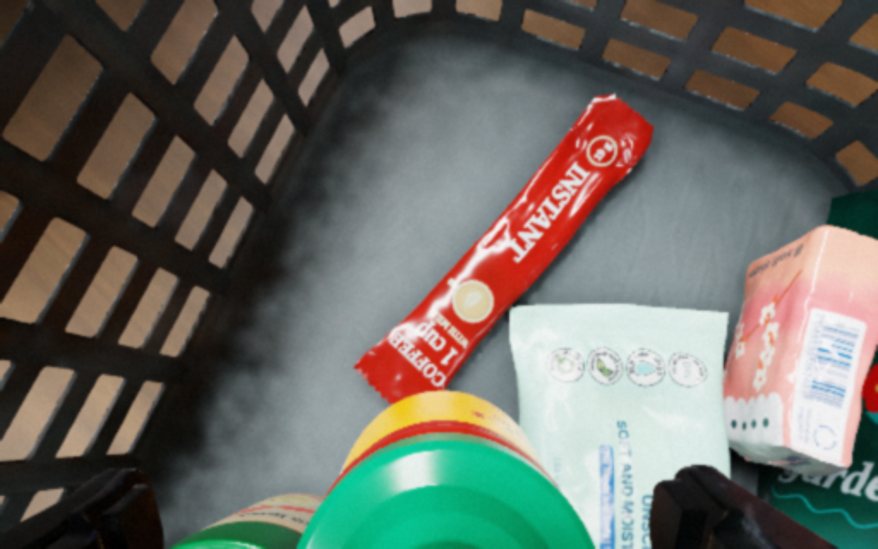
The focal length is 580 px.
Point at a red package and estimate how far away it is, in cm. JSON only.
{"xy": [446, 313], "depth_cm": 22.4}
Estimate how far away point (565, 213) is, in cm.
23.4
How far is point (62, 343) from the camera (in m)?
0.155
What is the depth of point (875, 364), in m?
0.184
